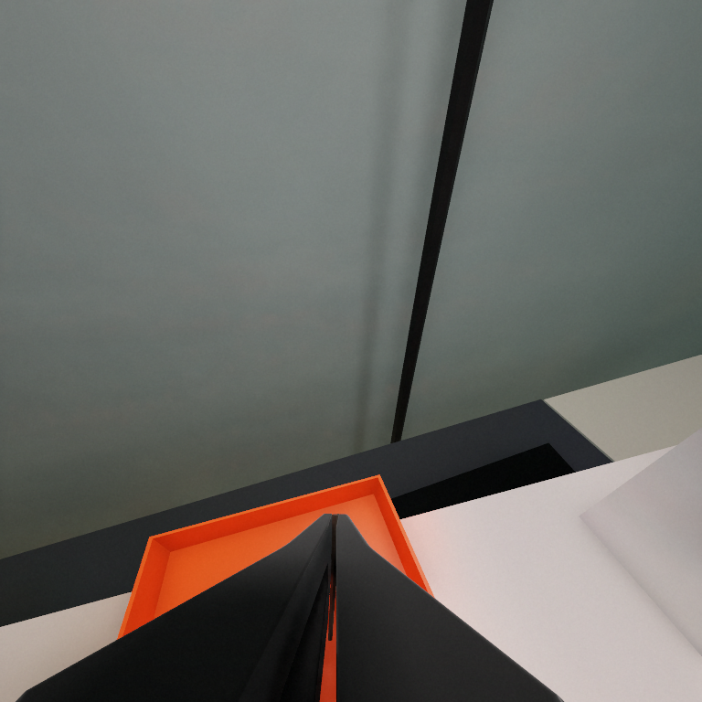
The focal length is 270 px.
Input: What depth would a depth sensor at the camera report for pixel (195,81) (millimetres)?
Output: The z-distance from the camera to pixel (195,81) is 152 mm.
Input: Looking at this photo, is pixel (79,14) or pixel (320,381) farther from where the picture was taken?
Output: Comparing how far pixel (79,14) and pixel (320,381) are from the camera, the farther is pixel (320,381).
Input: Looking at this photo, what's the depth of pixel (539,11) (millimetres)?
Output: Pixel (539,11) has a depth from the camera of 181 mm.
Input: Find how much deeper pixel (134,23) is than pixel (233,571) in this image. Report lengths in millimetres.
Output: Seen from the camera, pixel (134,23) lies further off than pixel (233,571) by about 27 mm.
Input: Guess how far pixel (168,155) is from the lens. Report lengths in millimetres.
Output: The distance between the lens and pixel (168,155) is 167 mm.
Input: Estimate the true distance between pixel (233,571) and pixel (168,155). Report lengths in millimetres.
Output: Straight-line distance, pixel (233,571) to pixel (168,155): 231 mm.
